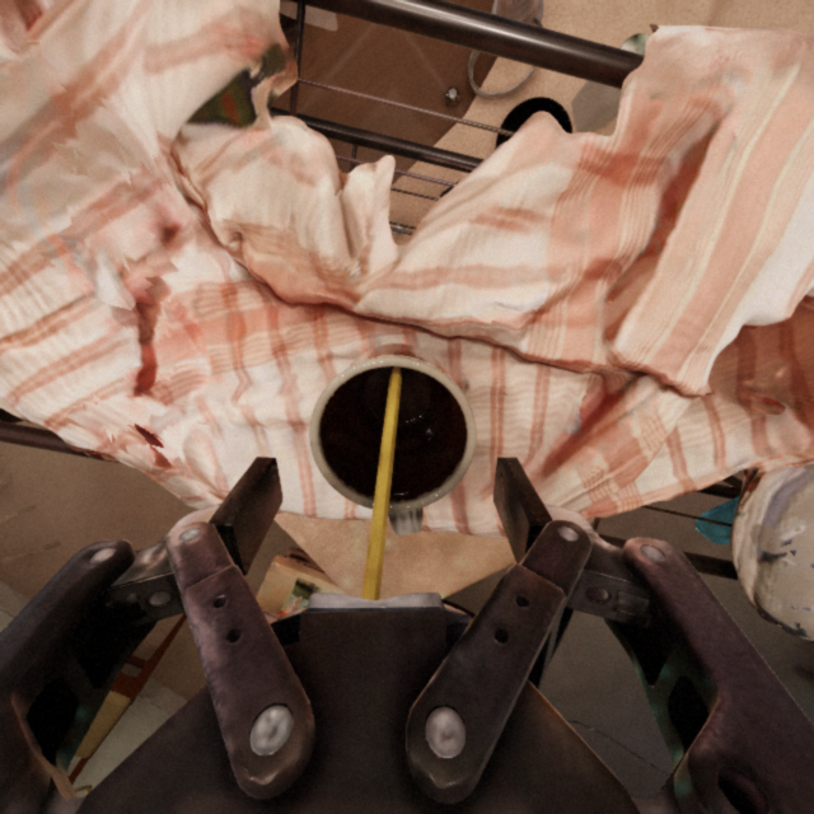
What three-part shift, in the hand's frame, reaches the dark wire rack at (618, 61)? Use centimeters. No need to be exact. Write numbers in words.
Right twelve centimetres, then up seventeen centimetres, then forward eleven centimetres
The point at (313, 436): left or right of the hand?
Left
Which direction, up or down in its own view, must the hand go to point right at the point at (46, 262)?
Up
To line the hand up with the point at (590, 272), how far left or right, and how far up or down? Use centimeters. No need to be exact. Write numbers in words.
Right eleven centimetres, then up seven centimetres
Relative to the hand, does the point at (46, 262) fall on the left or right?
Left
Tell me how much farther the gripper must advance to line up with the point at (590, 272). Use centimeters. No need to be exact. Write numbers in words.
Seven centimetres
